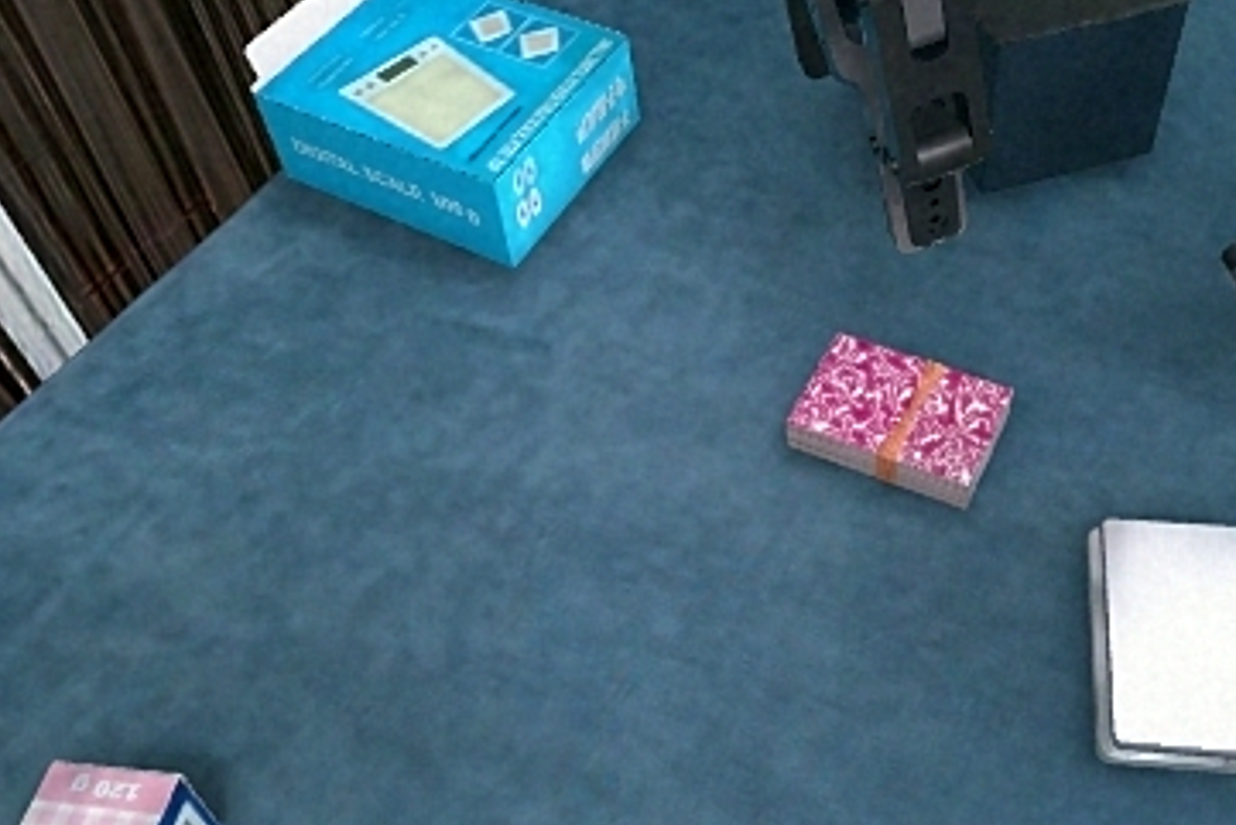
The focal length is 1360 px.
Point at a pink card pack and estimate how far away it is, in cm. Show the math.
Position in the image: (871, 426)
Edge pixels: (808, 385), (992, 451)
Size in the image = √((992 − 808)² + (451 − 385)²) = 195 px
Actual size ≈ 8.9 cm
Depth = focal length × actual size / size in the image = 1360 × 8.9 / 195 = 62.1 cm
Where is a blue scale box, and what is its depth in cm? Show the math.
Position in the image: (412, 87)
Edge pixels: (267, 28), (599, 164)
Size in the image = √((599 − 267)² + (164 − 28)²) = 359 px
Actual size ≈ 18.6 cm
Depth = focal length × actual size / size in the image = 1360 × 18.6 / 359 = 70.5 cm
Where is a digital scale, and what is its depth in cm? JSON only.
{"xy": [1220, 607], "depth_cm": 54.5}
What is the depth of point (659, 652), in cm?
56.4
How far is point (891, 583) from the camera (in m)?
0.580
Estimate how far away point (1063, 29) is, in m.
0.653
